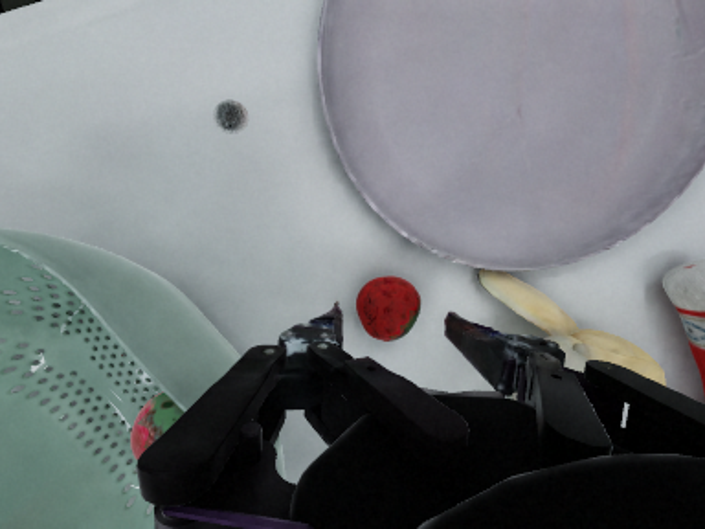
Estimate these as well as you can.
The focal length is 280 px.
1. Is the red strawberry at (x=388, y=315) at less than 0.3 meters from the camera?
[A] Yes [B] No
A
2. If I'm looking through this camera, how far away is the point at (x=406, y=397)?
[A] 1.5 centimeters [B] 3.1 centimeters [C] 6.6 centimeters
C
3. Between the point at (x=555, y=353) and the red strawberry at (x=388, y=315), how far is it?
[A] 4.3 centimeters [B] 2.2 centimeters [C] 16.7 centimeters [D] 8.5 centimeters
D
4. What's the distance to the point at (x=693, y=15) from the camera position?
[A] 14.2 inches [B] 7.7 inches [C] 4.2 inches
B
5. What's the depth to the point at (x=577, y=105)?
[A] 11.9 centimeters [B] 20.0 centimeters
B
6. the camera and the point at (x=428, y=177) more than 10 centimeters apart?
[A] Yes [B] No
A
